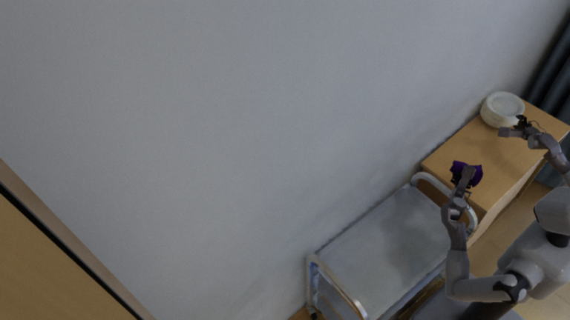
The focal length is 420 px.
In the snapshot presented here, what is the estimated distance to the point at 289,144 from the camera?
128.8 cm

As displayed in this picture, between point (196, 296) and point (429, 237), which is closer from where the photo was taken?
point (196, 296)

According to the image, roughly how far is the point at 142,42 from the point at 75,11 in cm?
12.8

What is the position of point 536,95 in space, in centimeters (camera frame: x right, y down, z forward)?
(162.5, -41.9, 271.9)

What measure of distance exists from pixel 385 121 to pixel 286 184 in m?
0.50

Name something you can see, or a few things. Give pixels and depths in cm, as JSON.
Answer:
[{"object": "white plate", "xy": [501, 99], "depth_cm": 233.4}]

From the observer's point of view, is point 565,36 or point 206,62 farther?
point 565,36

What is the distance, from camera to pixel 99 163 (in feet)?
2.80

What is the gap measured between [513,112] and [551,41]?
2.095ft

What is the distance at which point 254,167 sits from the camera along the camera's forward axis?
1.24 metres

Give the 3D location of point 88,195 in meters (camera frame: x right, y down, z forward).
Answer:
(-0.414, 0.076, 0.889)

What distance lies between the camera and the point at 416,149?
2.11 m

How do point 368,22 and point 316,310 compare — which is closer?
point 368,22

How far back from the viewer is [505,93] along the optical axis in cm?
234.4

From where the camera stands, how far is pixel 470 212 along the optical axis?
1.99 m

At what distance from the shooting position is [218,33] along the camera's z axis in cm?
85.3

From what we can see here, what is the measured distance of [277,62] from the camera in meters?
1.02

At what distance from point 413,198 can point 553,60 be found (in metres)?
1.24
